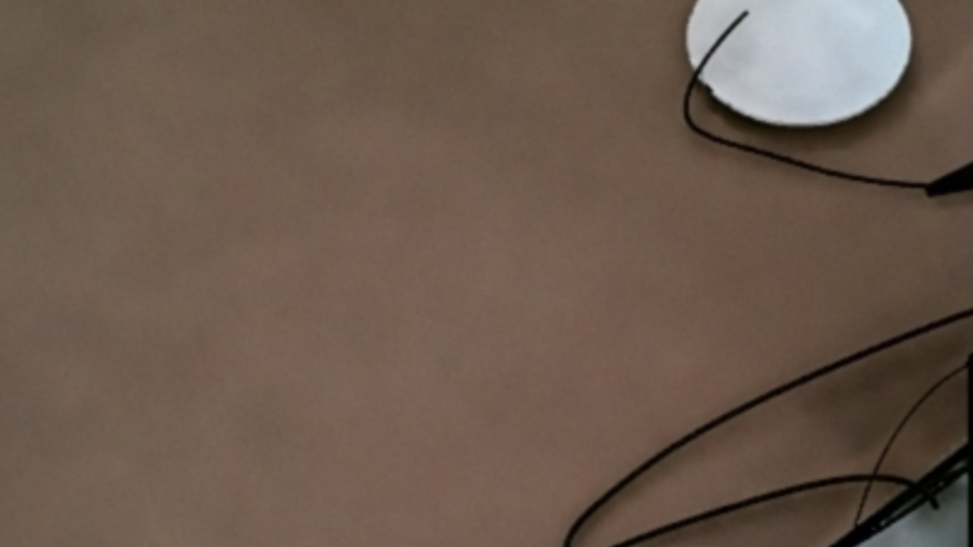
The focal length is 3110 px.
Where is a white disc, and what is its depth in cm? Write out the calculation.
Position in the image: (800, 63)
Edges: (687, 38), (909, 38)
Size in pixels = 909 − 687 = 222 px
True size ≈ 13.9 cm
Depth = focal length × true size ÷ size in pixels = 3110 × 13.9 ÷ 222 = 194.7 cm
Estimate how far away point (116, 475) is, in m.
1.810
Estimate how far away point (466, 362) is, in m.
1.843
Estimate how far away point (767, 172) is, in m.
1.910
